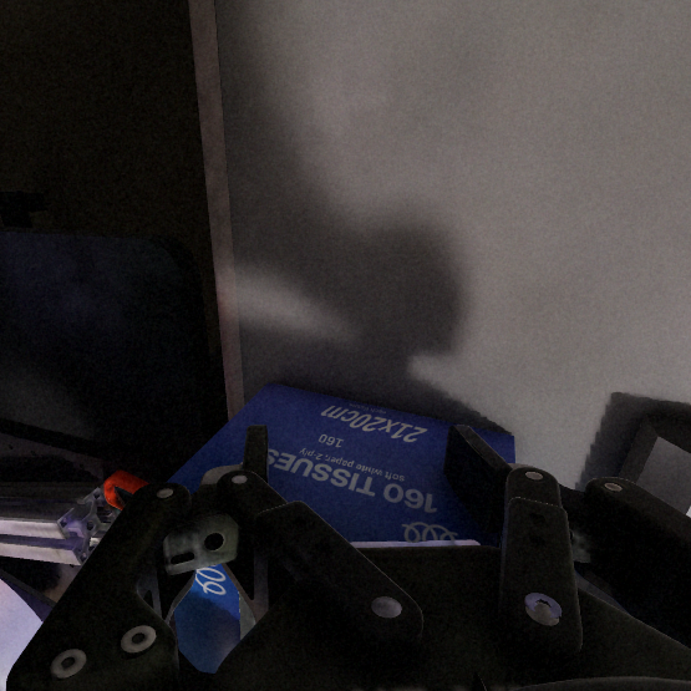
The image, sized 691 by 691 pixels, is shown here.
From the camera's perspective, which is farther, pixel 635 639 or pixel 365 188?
pixel 365 188

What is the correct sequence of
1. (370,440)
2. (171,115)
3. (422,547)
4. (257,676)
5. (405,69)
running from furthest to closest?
1. (171,115)
2. (370,440)
3. (405,69)
4. (422,547)
5. (257,676)

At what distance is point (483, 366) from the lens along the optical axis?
198mm

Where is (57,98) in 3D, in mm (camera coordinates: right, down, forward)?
(-663, -559, 1045)

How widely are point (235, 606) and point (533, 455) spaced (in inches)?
5.50

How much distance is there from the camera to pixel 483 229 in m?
0.180

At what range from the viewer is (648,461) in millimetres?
174

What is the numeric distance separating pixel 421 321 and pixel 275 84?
108 millimetres

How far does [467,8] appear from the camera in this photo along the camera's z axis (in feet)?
0.524

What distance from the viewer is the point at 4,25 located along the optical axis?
1020 millimetres

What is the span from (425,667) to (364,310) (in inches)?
5.92

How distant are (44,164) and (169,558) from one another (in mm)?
1334

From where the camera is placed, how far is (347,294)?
203mm

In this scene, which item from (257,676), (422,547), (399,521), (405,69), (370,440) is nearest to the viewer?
(257,676)

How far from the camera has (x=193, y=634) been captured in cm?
17.5

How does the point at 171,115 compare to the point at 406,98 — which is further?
the point at 171,115

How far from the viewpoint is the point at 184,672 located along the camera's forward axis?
0.068m

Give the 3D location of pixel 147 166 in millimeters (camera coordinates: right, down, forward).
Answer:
(-454, -401, 1041)

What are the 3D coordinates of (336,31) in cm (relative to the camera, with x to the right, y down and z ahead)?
(-0.4, -10.8, 17.1)

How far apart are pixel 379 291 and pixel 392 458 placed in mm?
70

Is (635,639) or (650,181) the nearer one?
(635,639)

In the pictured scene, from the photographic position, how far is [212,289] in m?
1.106

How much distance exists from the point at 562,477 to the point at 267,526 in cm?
16.0
